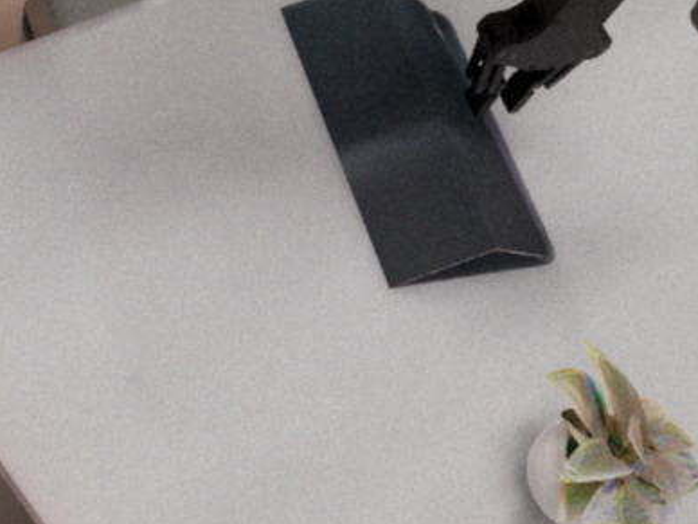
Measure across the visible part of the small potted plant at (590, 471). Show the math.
Physical size: about 8.5 cm
Edges: (550, 516), (654, 400)
Size in pixels = sqrt((654 - 550)^2 + (516 - 400)^2) = 156 px
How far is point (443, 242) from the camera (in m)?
0.580
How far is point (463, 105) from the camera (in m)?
0.657
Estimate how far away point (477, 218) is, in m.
0.585
